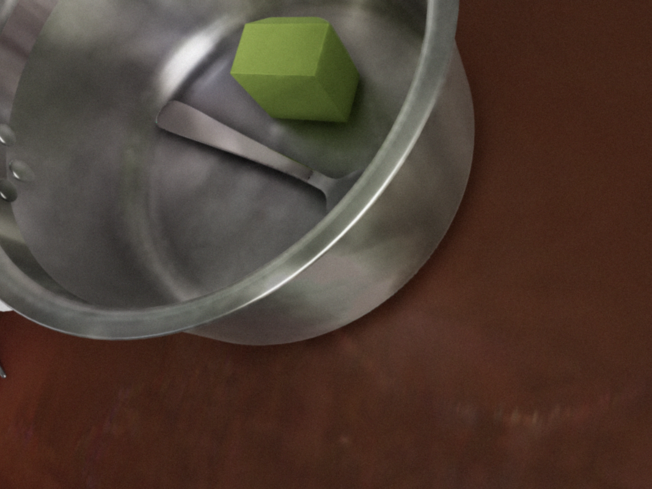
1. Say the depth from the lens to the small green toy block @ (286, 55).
8.3 inches
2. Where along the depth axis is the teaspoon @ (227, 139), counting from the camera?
9.5 inches
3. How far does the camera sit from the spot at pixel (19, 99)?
8.4 inches
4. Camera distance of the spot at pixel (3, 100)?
8.1 inches
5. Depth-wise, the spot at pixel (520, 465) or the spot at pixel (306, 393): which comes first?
the spot at pixel (520, 465)
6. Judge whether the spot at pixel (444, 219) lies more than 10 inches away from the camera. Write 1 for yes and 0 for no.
0
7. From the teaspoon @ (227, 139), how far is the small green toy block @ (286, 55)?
1.8 inches
